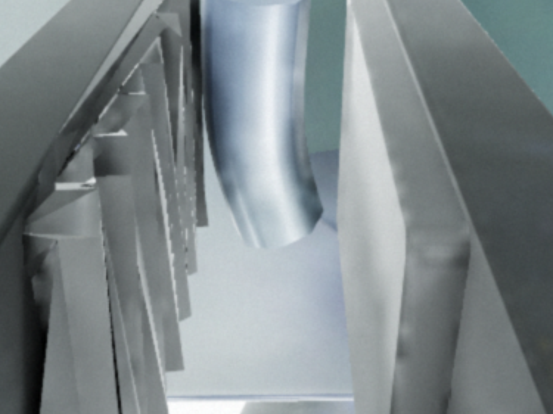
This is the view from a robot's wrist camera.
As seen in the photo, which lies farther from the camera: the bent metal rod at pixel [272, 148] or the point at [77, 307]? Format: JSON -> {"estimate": "bent metal rod at pixel [272, 148]"}
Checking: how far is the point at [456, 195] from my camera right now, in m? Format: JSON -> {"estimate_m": 0.039}
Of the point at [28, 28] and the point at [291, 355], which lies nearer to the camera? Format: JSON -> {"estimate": "point at [28, 28]"}
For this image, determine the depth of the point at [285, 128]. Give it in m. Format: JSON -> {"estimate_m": 0.074}
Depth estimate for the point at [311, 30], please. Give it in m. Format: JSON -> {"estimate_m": 0.116}
